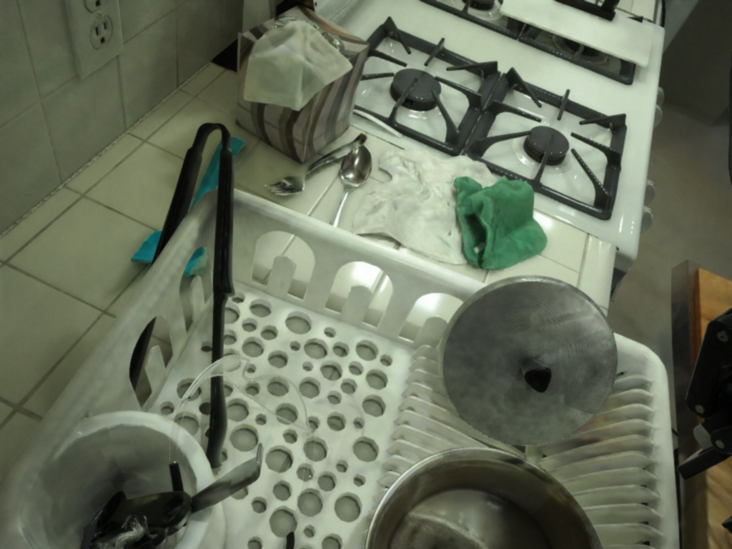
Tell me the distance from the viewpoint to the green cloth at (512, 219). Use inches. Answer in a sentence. The distance between the lens and the green cloth at (512, 219) is 29.5 inches.
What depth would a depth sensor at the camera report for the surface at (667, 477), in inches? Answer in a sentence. The surface at (667, 477) appears at a camera distance of 18.0 inches.
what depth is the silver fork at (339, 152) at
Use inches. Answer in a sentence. Relative to the camera, the silver fork at (339, 152) sits at a depth of 29.9 inches.
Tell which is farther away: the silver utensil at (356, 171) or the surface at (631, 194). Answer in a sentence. From the camera's viewpoint, the farther of the silver utensil at (356, 171) and the surface at (631, 194) is the surface at (631, 194).
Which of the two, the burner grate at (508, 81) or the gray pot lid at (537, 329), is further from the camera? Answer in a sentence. Between the gray pot lid at (537, 329) and the burner grate at (508, 81), the one that lies farther from the camera is the burner grate.
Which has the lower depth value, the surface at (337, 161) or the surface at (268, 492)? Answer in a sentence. Between the surface at (268, 492) and the surface at (337, 161), the nearer to the camera turns out to be the surface at (268, 492).
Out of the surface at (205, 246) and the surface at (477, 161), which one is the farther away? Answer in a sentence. Between the surface at (205, 246) and the surface at (477, 161), the more distant from the lens is the surface at (477, 161).
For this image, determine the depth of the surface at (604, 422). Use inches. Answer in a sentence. The range from the camera to the surface at (604, 422) is 20.5 inches.
